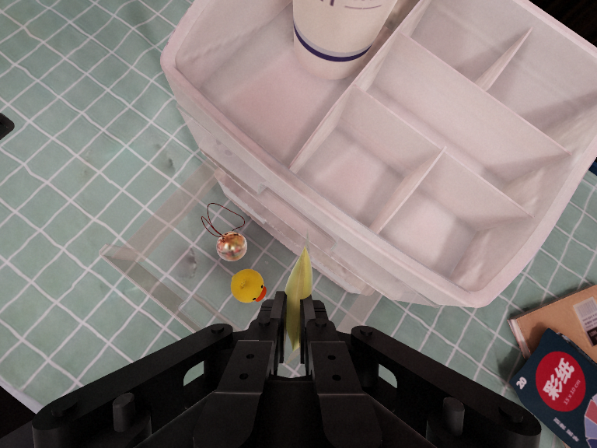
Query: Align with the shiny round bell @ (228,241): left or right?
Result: Left
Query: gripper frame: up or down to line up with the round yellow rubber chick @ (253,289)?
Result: Down
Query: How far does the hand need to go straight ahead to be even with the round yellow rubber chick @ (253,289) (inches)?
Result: 3.4 in
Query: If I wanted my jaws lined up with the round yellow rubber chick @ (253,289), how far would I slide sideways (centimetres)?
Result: Left by 3.7 cm
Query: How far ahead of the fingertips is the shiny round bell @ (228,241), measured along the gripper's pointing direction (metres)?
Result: 0.100 m
